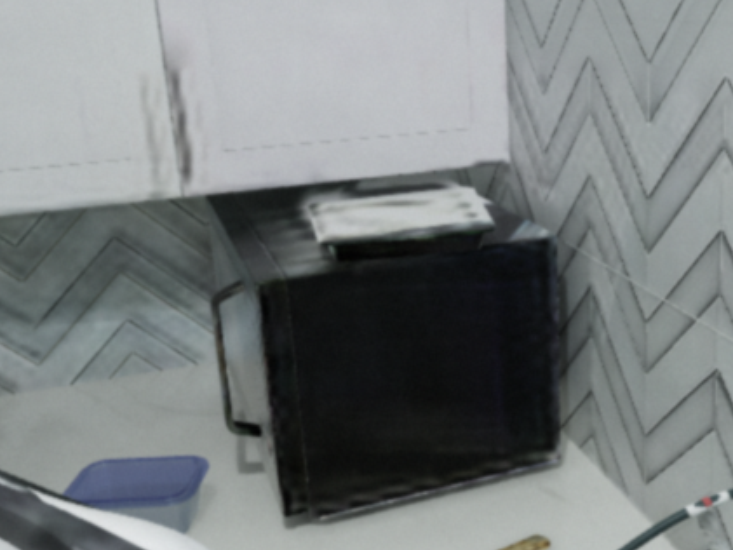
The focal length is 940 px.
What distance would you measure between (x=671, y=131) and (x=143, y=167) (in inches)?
28.19

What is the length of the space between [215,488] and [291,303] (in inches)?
14.01

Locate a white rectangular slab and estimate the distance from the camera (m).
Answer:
[413, 214], 1.202 m

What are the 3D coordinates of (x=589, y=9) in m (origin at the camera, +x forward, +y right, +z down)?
(1.096, 0.267, -0.318)

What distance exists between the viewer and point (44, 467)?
1.434m

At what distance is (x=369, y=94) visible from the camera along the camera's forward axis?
1.366 metres

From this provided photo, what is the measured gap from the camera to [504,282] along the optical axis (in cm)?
116.8

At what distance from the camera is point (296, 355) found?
3.682 feet

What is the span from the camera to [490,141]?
1414 millimetres

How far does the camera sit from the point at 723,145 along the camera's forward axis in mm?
855

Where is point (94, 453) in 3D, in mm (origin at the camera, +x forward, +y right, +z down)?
(1460, -388, 260)

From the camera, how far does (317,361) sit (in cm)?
113.1

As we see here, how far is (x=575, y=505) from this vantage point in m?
1.178
